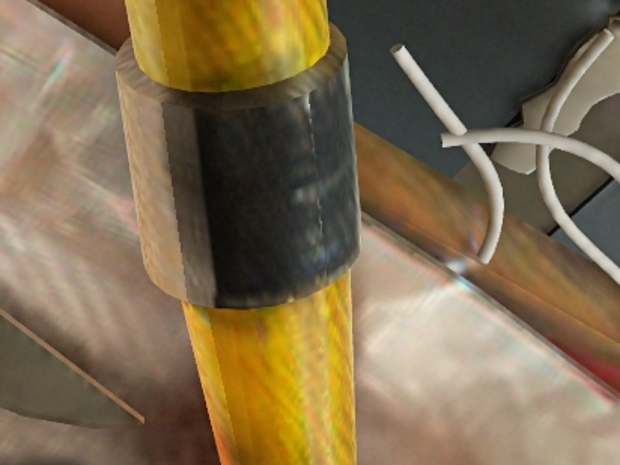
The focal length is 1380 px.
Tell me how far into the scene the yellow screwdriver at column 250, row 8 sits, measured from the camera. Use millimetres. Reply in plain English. 127 millimeters or so.
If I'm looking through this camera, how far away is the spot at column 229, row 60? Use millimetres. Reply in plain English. Somewhere near 129 millimeters.
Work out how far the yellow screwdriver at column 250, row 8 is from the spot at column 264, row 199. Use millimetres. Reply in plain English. It's about 19 millimeters.
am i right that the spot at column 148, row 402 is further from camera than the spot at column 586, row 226 nope
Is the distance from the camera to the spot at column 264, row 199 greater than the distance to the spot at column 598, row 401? nope
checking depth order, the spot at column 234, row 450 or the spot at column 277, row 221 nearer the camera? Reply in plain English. The spot at column 277, row 221, by the look of it.
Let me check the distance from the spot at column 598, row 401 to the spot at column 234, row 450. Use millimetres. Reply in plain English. roughly 49 millimeters
